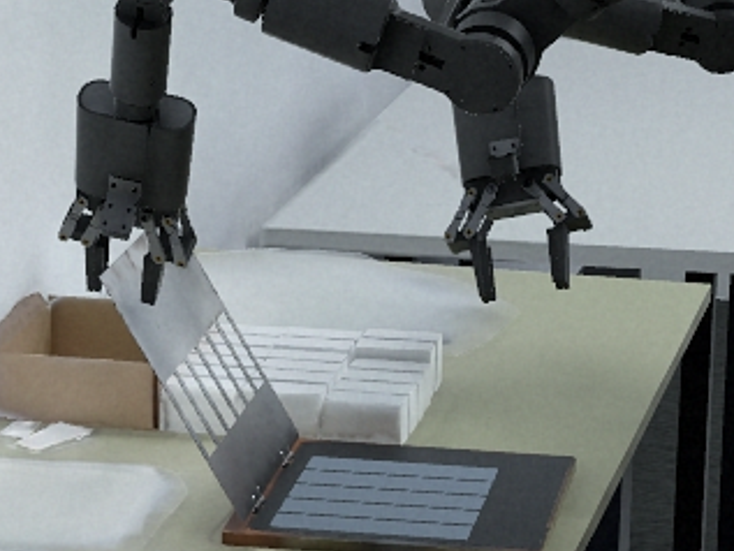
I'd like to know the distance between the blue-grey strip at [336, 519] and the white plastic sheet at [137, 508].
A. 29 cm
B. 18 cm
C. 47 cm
B
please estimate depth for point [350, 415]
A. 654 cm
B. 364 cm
B
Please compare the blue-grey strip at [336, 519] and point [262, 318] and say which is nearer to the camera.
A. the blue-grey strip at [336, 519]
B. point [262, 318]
A
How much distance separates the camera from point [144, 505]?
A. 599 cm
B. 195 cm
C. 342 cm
C
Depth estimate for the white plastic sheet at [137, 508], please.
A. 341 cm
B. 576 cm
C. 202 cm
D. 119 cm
A
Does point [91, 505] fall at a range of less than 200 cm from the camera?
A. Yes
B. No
B
